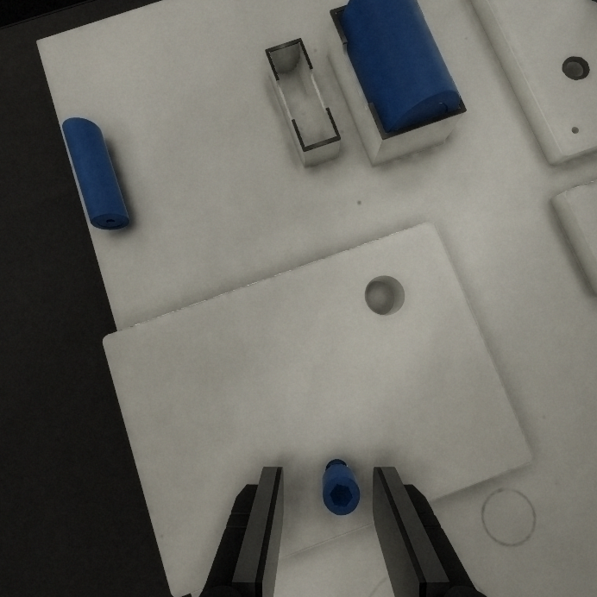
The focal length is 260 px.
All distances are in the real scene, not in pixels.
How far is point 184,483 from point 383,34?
0.640ft

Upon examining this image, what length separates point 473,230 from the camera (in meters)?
0.123

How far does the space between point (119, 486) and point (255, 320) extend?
0.341 ft

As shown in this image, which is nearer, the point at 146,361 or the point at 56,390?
the point at 146,361

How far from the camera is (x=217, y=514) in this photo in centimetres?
10.5

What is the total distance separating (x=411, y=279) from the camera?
0.357ft

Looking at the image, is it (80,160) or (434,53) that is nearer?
(434,53)

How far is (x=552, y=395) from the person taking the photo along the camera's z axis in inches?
4.48

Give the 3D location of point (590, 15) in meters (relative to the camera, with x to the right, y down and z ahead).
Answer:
(0.144, -0.139, 0.120)

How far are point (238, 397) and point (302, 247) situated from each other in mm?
73

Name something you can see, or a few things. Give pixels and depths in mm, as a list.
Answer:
- thin blue cylinder (103, 195): 120 mm
- small blue fastener (345, 488): 93 mm
- large blue cylinder (388, 49): 101 mm

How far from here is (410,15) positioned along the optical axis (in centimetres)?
9.9

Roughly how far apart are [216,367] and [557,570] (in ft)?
0.555

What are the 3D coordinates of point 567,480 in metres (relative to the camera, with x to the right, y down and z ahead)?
(0.119, 0.080, 0.110)

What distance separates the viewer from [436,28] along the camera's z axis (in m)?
0.134

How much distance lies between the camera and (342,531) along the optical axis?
101 mm

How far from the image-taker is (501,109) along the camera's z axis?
0.419 ft
